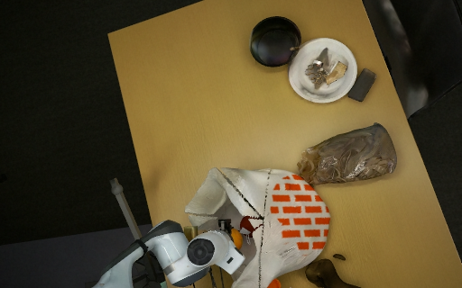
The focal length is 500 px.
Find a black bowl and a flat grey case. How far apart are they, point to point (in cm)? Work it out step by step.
Black bowl: at (277, 43), depth ≈ 175.3 cm
Flat grey case: at (364, 85), depth ≈ 165.8 cm
Difference in the image plane ≈ 32.0 cm
Depth difference = 175.3 − 165.8 = 9.5 cm
Distance = √(difference in the image plane² + depth difference²) = √(32.0² + 9.5²) = 33.4 cm
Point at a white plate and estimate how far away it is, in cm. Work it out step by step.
Location: (305, 54)
Opposite edges: (304, 98), (342, 43)
Apparent span = √((342 − 304)² + (98 − 43)²) = 67 px
Real span ≈ 23.1 cm
Distance = focal length × real span ÷ apparent span = 500 × 23.1 ÷ 67 = 172.4 cm
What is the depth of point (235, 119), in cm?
172.8
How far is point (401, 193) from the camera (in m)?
1.58
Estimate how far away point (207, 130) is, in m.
1.74
